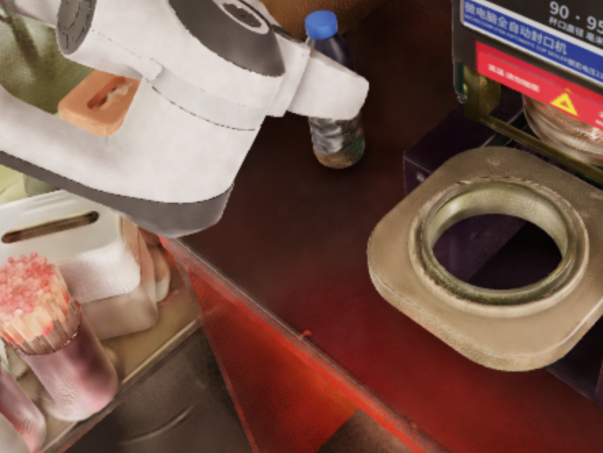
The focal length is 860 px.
From the viewpoint of this photo, the beige cup tray at [507, 342] is 54.5 centimetres away.
The beige cup tray at [507, 342] and the white tissue box at [78, 282] sit about 69.6 centimetres from each other.
Depth comparison of the white tissue box at [78, 282] and the point at [483, 238]: the farther is the white tissue box at [78, 282].
